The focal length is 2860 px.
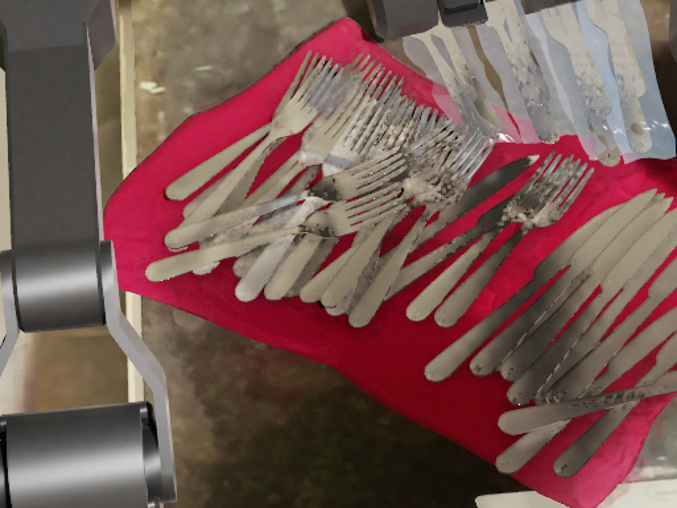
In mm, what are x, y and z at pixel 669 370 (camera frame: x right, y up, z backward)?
(200, -70, -1729)

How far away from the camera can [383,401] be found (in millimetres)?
1723

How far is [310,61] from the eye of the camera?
187.9cm

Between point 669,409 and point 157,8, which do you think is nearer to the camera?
point 669,409

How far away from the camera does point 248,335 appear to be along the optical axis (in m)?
1.759

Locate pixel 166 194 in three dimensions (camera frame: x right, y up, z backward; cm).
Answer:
(-10.9, 3.8, -181.7)

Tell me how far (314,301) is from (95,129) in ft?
1.543

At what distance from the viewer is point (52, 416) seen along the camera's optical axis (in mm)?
1255

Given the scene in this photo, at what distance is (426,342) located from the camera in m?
1.750

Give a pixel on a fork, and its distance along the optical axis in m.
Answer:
(450, 185), 1.819 m

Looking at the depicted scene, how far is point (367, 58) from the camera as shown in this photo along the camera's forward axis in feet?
6.162

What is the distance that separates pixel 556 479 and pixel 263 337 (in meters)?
0.206

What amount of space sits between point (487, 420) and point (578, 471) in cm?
6.6

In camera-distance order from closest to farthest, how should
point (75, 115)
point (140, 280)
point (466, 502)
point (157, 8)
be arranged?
point (75, 115) < point (466, 502) < point (140, 280) < point (157, 8)

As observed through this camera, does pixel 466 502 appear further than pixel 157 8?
No

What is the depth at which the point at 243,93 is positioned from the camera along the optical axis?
1871 mm

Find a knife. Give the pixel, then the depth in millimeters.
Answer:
[434, 260], 1786 millimeters

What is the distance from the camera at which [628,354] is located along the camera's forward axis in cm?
173.5

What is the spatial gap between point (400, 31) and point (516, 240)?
0.497ft
